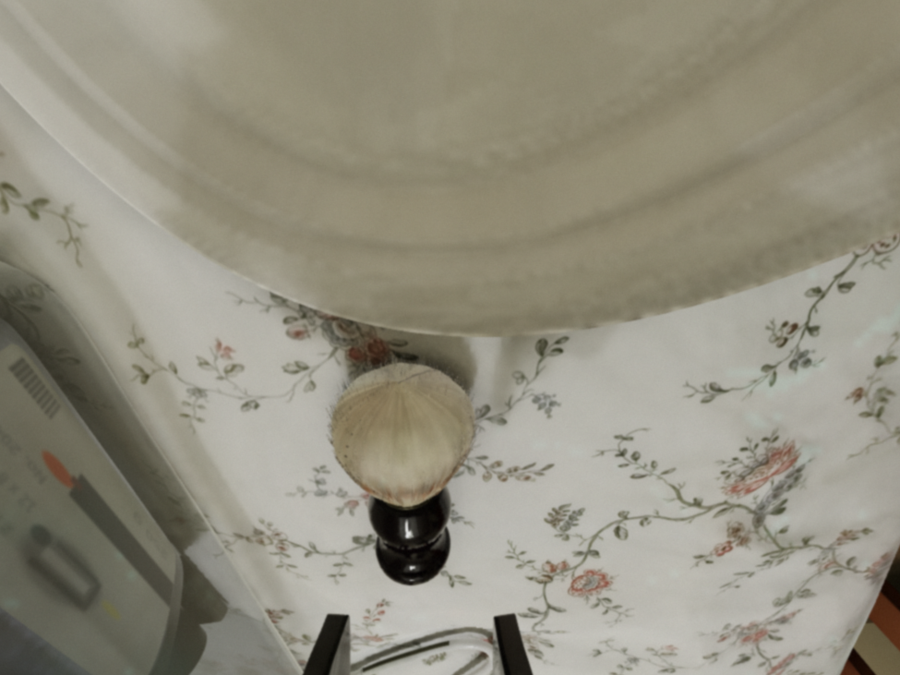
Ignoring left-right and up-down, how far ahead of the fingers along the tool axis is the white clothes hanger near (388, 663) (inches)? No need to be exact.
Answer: approx. 6in
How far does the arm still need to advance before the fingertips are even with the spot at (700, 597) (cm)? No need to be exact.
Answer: approx. 10cm
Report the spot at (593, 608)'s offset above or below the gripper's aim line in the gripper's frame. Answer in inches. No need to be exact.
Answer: down by 3in
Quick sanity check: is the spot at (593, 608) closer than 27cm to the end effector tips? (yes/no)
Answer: yes
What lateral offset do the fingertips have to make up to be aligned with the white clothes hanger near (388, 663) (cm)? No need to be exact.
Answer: left by 4cm
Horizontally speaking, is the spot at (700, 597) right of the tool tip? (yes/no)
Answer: yes
